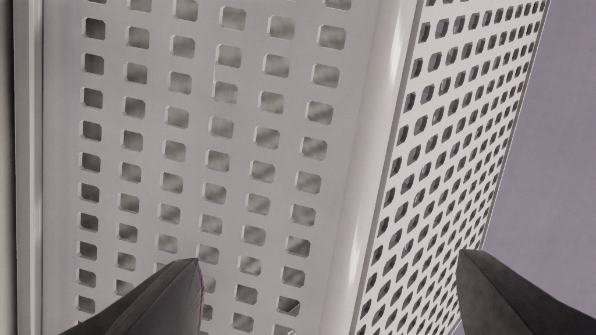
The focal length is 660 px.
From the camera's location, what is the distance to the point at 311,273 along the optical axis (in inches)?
7.93

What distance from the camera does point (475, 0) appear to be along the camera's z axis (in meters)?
0.221

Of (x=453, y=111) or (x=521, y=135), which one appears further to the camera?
(x=521, y=135)

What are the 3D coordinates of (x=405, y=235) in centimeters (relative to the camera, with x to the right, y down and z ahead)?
(3.8, 2.4, 23.4)

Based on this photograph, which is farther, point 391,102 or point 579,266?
point 579,266

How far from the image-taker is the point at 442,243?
0.970 ft

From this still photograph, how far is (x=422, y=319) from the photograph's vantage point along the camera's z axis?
303 mm

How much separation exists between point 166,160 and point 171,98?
20 millimetres

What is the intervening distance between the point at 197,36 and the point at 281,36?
0.466 feet

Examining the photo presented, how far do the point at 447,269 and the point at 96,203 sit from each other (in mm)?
176

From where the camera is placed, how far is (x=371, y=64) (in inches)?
6.94

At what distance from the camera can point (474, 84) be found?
0.253 metres

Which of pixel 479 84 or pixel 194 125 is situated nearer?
pixel 194 125

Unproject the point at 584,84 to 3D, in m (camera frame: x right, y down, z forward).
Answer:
(0.222, -0.064, 0.512)

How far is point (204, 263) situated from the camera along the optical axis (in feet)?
0.690

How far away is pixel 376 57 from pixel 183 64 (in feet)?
0.183

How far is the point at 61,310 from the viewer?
0.761 ft

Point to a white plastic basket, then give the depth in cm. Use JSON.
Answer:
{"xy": [344, 257], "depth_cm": 19.7}
